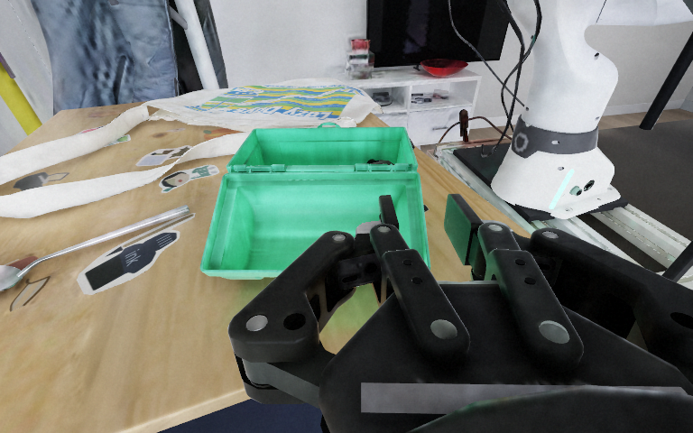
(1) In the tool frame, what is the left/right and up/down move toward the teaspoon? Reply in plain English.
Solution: To aim the arm at the teaspoon, jog it 284 mm left and 63 mm down.
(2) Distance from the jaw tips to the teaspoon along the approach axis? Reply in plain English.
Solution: In the pointing direction, the distance still to close between the jaws and the teaspoon is 13 mm.
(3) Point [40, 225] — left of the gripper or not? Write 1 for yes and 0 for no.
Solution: 1
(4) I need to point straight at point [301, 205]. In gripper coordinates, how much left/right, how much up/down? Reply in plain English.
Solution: To center point [301, 205] on the tool axis, the gripper moves 76 mm left and 24 mm down.
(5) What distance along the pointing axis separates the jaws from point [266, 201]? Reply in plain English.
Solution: To be level with point [266, 201], the gripper must still advance 58 mm.
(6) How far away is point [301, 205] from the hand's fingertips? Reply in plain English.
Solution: The gap between the jaw tips and point [301, 205] is about 98 mm.
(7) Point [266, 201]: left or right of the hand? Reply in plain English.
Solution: With the gripper as reference, point [266, 201] sits to the left.
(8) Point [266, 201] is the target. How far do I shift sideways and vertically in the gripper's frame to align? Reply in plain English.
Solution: To center point [266, 201] on the tool axis, the gripper moves 103 mm left and 21 mm down.
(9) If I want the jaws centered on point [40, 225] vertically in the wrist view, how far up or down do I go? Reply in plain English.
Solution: Viewed through the wrist-mounted camera, point [40, 225] is displaced vertically from the gripper's boresight by 55 mm down.
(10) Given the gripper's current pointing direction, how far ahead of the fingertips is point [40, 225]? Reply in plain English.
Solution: Point [40, 225] lies ahead of the gripper tips, along the gripper axis, by 75 mm.
